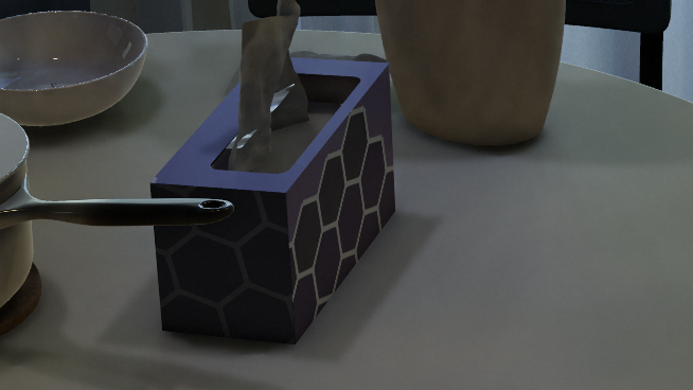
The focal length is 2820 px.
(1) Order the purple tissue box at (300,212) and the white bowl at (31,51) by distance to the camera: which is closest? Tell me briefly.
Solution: The purple tissue box is nearer.
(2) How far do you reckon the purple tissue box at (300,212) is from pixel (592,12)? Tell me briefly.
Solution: That's roughly 0.98 m.
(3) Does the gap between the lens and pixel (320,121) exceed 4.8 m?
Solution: No.
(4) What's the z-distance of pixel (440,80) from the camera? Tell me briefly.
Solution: It's roughly 2.32 m from the lens.
